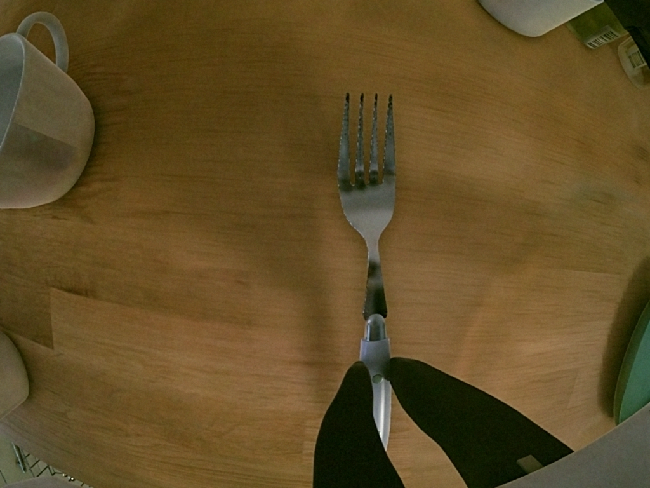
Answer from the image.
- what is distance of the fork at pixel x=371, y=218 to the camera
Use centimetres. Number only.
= 14.2
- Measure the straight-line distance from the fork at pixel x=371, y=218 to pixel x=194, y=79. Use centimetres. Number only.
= 14.3
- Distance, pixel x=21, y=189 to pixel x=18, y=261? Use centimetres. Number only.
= 10.2
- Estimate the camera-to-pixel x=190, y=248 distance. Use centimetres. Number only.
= 16.9
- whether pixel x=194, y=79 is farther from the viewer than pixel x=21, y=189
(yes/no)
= Yes.
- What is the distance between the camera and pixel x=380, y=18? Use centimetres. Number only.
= 17.2
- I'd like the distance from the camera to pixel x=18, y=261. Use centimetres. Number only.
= 15.9
